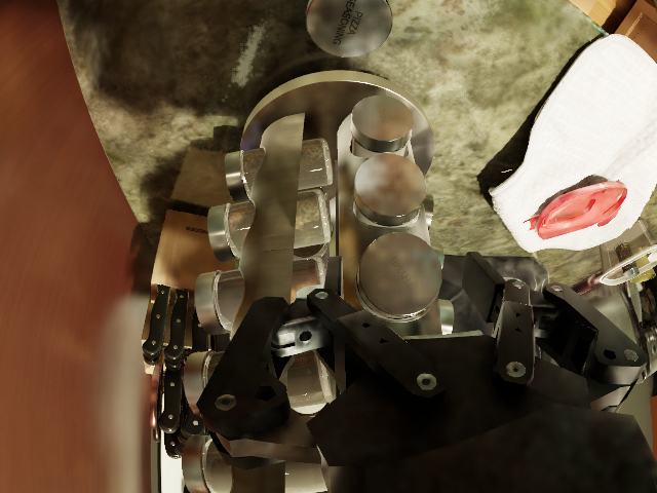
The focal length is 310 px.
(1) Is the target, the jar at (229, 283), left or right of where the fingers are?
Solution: left
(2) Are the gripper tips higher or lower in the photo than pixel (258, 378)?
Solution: higher
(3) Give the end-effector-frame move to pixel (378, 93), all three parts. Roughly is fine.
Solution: left: 0 centimetres, up: 10 centimetres, forward: 11 centimetres
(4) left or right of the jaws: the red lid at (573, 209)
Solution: right
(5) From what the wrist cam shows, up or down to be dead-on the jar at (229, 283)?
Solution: down
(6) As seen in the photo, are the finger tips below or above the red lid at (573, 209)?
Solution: below
